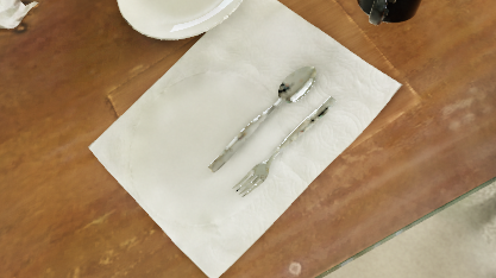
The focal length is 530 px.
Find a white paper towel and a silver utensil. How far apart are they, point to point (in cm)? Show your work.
White paper towel: at (208, 114), depth ≈ 75.0 cm
Silver utensil: at (293, 92), depth ≈ 72.7 cm
Offset across the image ≈ 12.0 cm
Depth offset = 75.0 - 72.7 = 2.3 cm
Straight-line distance = √(offset across the image² + depth offset²) = √(12.0² + 2.3²) = 12.2 cm
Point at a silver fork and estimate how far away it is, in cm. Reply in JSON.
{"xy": [263, 169], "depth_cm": 69.7}
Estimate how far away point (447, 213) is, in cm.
139.0
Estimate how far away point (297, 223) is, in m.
0.67
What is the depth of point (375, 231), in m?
0.64
